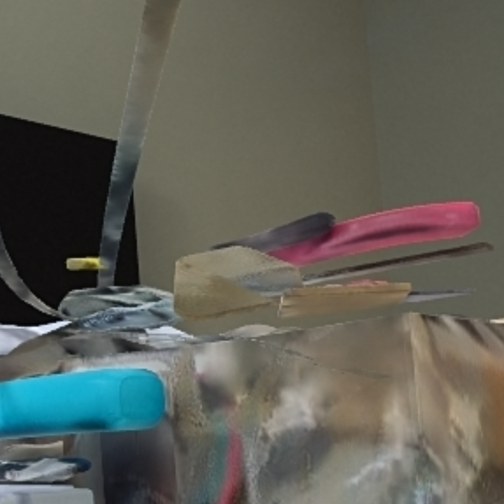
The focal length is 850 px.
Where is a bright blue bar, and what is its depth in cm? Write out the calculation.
Position in the image: (120, 396)
Edge pixels: (2, 382), (6, 438)
Apparent span = √((6 - 2)² + (438 - 382)²) = 56 px
True span ≈ 1.6 cm
Depth = focal length · true span / apparent span = 850 · 1.6 / 56 = 24.3 cm
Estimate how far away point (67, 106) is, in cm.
176.5
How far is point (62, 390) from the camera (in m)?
0.228
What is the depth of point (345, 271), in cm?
27.7
